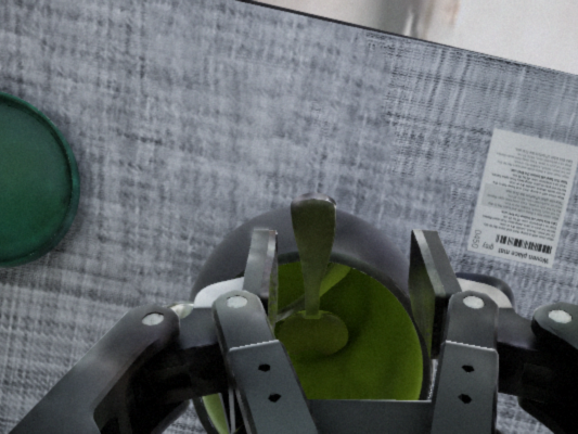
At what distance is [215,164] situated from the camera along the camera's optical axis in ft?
1.10

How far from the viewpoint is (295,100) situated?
1.087 feet

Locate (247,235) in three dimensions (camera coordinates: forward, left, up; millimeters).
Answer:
(259, 16, -7)

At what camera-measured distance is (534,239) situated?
33.7 centimetres

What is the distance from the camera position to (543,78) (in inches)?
12.89

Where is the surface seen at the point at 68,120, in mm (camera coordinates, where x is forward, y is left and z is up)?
(335, 110, 48)

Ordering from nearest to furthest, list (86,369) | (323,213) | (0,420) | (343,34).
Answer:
(86,369) < (323,213) < (343,34) < (0,420)

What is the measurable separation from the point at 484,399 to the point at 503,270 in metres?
0.23

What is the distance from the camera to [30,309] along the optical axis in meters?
0.35

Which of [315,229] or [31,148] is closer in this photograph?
[315,229]

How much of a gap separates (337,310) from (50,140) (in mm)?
167

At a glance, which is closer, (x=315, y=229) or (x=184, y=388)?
(x=184, y=388)

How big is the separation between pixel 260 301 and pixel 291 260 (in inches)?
2.77

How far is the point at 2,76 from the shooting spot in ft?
1.09

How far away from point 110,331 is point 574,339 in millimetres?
102

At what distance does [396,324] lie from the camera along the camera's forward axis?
1.041 ft

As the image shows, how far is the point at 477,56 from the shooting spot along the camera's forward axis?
0.33m
